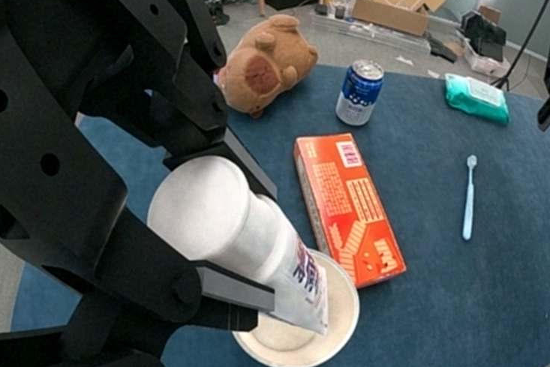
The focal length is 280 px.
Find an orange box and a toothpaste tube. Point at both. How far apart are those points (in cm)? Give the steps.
Orange box: at (332, 160), depth ≈ 39.0 cm
Toothpaste tube: at (309, 287), depth ≈ 10.4 cm
Gap across the image ≈ 6.7 cm
Depth gap = 39.0 − 10.4 = 28.6 cm
Distance = √(gap across the image² + depth gap²) = √(6.7² + 28.6²) = 29.4 cm
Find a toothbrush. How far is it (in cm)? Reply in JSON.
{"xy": [469, 197], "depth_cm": 42.1}
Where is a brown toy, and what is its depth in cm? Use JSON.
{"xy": [281, 52], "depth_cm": 47.0}
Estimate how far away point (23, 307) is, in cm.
23.6
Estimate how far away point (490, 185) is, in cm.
45.3
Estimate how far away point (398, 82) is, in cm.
61.4
